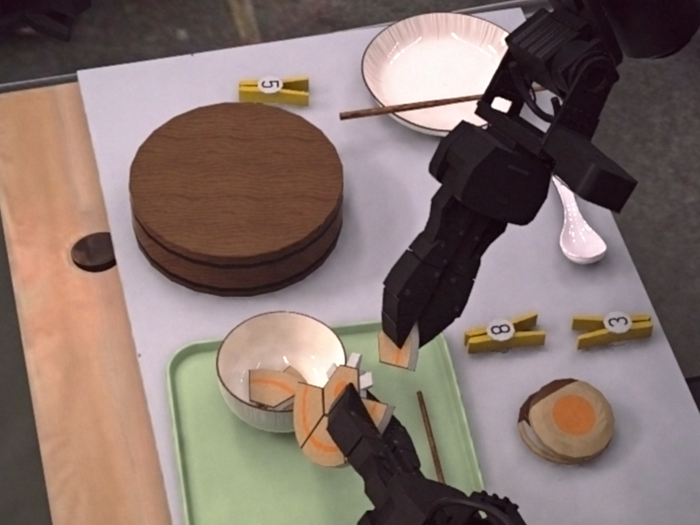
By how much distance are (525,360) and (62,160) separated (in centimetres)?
53.8

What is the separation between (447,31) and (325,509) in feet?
2.05

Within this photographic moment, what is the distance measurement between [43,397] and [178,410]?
5.31 inches

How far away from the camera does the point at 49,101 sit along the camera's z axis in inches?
79.26

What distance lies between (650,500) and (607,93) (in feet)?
1.33

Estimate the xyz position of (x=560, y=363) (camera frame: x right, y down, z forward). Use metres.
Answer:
(0.197, 0.094, 1.764)

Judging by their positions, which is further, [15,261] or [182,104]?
[182,104]

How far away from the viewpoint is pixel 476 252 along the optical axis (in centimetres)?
151.8

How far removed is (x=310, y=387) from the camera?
1.60 metres

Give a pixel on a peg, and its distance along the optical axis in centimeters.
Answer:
[611, 335], 177.0 centimeters

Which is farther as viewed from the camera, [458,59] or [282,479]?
[458,59]

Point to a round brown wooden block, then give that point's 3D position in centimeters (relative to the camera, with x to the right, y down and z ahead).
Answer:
(241, 180), at (-10.5, -7.9, 182.7)

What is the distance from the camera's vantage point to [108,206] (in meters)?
1.89

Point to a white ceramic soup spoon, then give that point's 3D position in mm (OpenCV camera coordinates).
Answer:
(581, 239), at (229, -23, 1863)

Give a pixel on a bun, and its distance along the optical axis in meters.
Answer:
(574, 406), 1.692 meters

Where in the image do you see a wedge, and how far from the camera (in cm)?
[400, 361], 152.0 cm

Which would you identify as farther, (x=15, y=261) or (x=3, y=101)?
(x=3, y=101)

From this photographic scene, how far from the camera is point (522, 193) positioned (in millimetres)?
1489

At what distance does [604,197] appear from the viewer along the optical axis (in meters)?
1.40

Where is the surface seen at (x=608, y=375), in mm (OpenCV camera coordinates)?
(242, 105, 1756)

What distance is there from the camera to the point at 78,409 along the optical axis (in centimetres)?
174.4

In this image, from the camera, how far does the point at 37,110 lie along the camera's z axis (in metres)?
2.00
